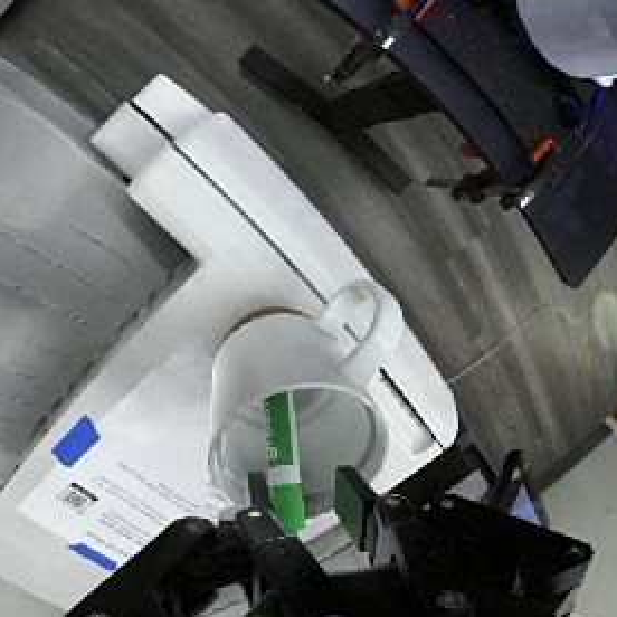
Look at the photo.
Going straight from the green marker at [273, 419] to the spot at pixel [555, 233] covers 438 mm.
The camera's distance to the green marker at [273, 419] comes out to 207 mm.
Given the spot at pixel [267, 115] and the spot at pixel [443, 461], the farther one from the lens is the spot at pixel [267, 115].
A string stretched from the spot at pixel [539, 276] to the spot at pixel [463, 486] would measure 1333 mm.
Between the spot at pixel [463, 486] and the spot at pixel [54, 443], the one more in the foreground is the spot at pixel [54, 443].
